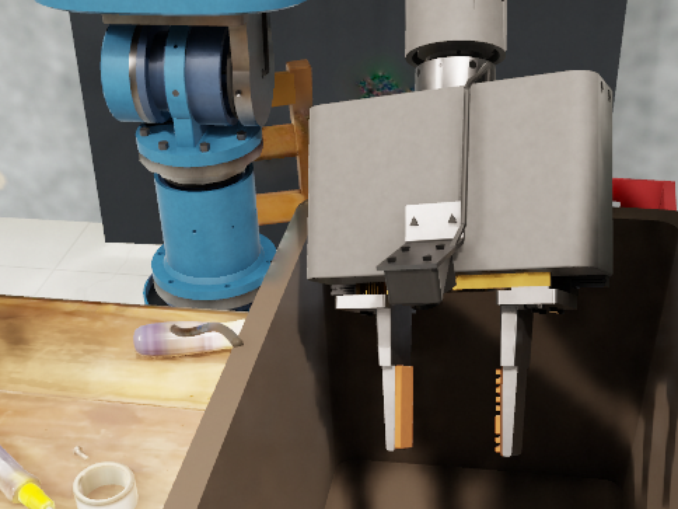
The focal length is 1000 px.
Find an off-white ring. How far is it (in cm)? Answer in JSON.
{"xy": [86, 485], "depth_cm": 66.0}
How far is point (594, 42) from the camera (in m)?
1.961
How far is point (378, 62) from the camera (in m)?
2.088
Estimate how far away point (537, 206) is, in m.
0.422
